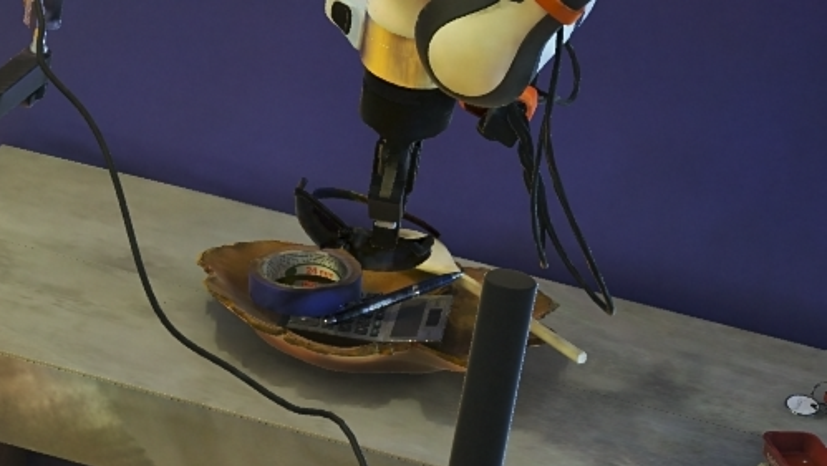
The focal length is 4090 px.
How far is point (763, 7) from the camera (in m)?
3.590
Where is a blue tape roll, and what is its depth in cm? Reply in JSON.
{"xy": [262, 267], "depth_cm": 351.8}
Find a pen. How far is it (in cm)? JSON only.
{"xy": [382, 302], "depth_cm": 350.1}
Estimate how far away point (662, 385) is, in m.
3.548
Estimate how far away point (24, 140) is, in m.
3.815
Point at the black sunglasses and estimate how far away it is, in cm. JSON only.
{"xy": [333, 229], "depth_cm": 341.0}
